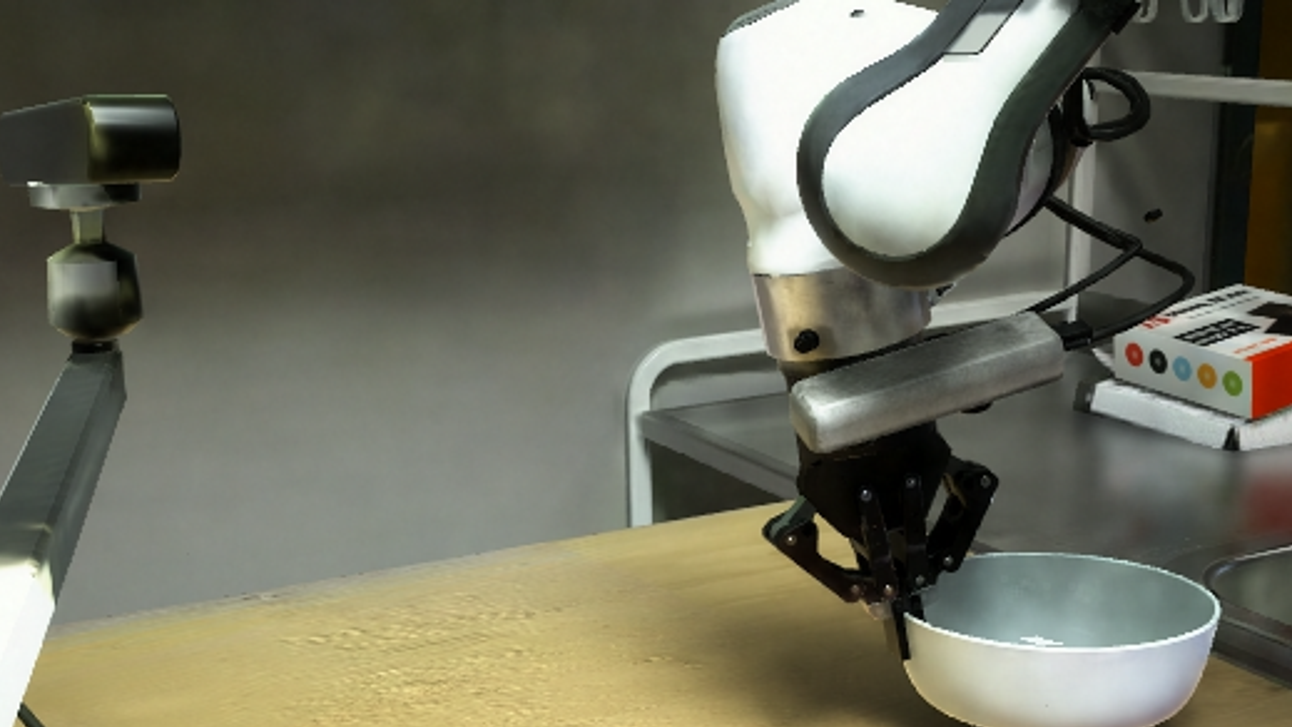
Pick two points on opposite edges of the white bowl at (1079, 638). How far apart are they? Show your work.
Physical span ≈ 15.7 cm
Edges: (908, 646), (1211, 646)
Span in the image = 1211 − 908 = 303 px
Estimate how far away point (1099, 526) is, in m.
1.461
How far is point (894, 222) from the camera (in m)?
0.823
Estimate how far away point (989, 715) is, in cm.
100.5
